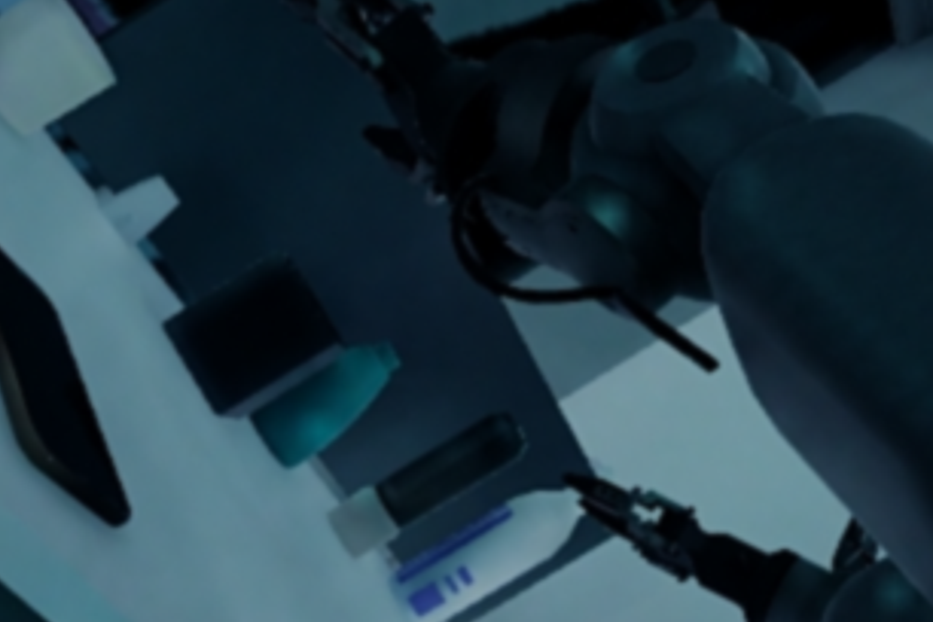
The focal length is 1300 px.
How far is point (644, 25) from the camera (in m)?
0.54
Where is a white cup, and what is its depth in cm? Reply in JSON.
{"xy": [47, 68], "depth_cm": 90.3}
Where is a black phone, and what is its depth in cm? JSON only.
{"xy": [25, 385], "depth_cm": 58.7}
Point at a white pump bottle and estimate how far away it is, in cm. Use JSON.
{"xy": [431, 596], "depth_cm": 132.9}
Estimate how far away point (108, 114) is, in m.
1.02
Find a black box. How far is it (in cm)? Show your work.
Pixel: (294, 333)
Endpoints: (221, 283), (287, 389)
Apparent span = √((287 - 221)² + (389 - 283)²) = 125 px
Real span ≈ 10.4 cm
Distance from the camera = focal length × real span / apparent span = 1300 × 10.4 / 125 = 108.2 cm
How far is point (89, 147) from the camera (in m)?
1.03
